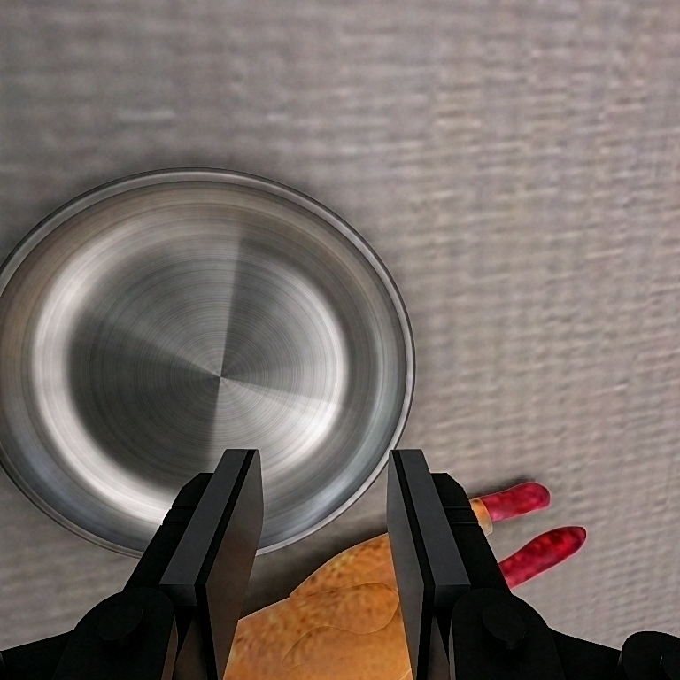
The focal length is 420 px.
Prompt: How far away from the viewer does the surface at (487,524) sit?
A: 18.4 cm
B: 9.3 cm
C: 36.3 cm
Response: A

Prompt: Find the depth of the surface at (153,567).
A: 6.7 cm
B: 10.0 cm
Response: A

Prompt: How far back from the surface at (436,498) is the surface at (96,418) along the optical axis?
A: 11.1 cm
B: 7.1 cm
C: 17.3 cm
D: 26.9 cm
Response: B

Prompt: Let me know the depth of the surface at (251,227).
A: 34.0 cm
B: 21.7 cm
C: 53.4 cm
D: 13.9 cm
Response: D

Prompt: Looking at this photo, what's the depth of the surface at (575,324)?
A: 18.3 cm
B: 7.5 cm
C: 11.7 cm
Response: A

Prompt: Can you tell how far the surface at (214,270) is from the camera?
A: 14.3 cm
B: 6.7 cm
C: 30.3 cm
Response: A

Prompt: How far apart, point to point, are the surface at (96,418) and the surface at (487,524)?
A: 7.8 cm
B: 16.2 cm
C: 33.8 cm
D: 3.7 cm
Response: B

